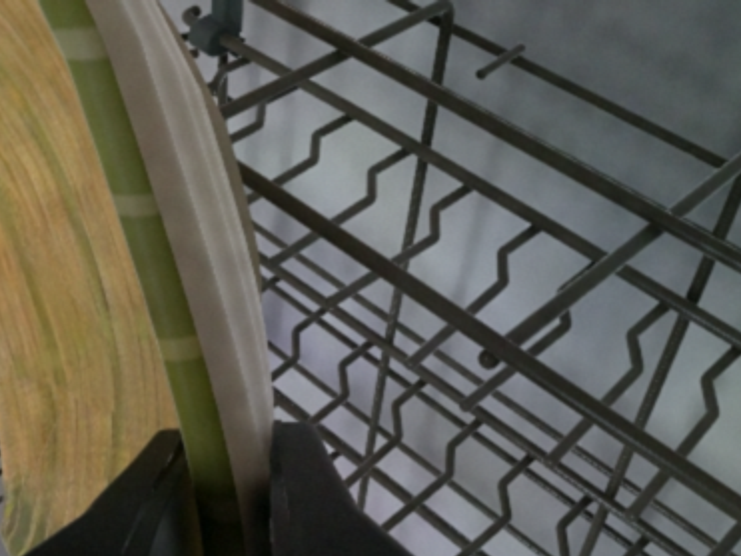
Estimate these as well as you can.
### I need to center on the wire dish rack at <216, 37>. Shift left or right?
left

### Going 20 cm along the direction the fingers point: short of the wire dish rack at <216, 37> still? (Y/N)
Y.

